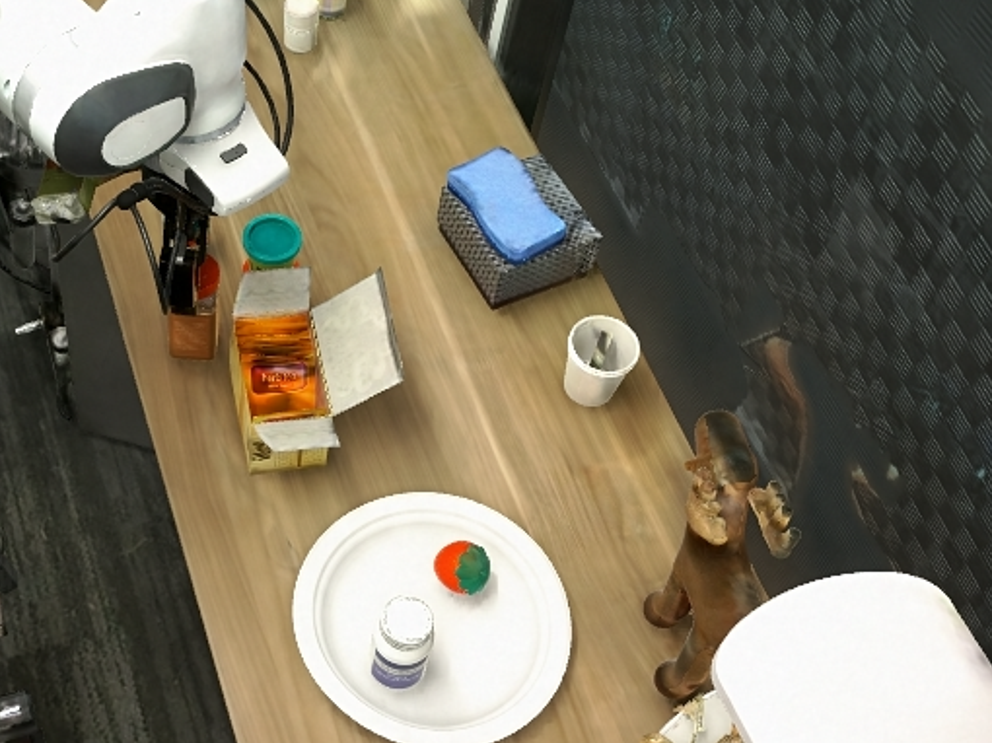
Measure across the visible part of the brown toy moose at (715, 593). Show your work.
Actual size: about 19.3 cm
Endpoints: (685, 696), (755, 457)
Size in the image = sqrt((755 - 685)^2 + (696 - 457)^2) = 249 px
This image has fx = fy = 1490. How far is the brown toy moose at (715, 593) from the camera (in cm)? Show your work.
Distance = focal length * actual size / size in the image = 1490 * 19.3 / 249 = 115.5 cm
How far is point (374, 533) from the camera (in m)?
1.226
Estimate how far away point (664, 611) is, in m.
1.173
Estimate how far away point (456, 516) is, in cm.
123.3
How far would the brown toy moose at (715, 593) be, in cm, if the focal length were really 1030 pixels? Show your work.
Distance = focal length * actual size / size in the image = 1030 * 19.3 / 249 = 79.8 cm
